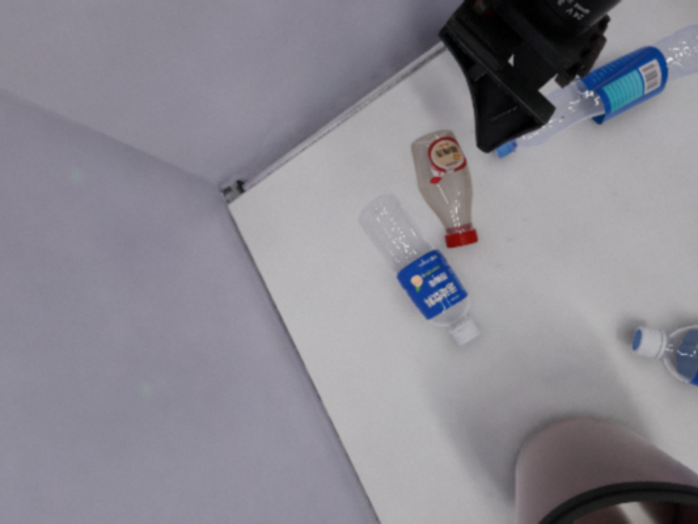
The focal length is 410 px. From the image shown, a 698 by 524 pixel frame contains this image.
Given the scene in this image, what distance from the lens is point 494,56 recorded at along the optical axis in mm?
291

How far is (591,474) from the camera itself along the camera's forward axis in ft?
1.039

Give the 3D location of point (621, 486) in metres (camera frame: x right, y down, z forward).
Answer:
(0.175, 0.144, 0.273)

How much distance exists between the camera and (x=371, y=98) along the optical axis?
62.9 cm

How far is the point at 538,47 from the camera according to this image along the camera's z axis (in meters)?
0.294

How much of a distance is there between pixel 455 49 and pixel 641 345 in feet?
1.187

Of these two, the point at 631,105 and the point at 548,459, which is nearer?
the point at 548,459

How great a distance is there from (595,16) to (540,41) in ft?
0.110

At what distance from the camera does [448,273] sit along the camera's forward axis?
20.02 inches

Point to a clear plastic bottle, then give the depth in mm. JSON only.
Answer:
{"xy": [447, 201], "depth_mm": 519}

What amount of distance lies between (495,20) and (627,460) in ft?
1.135

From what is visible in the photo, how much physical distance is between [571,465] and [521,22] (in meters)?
0.342

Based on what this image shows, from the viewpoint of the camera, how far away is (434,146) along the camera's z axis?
51.5cm

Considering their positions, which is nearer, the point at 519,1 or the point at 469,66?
the point at 519,1

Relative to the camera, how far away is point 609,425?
45.5cm

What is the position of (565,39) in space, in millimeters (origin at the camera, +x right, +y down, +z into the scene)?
(151, -154, 296)

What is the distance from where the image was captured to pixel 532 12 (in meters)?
0.289

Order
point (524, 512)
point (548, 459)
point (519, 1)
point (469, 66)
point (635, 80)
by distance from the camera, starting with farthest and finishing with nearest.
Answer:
point (635, 80) → point (548, 459) → point (524, 512) → point (469, 66) → point (519, 1)
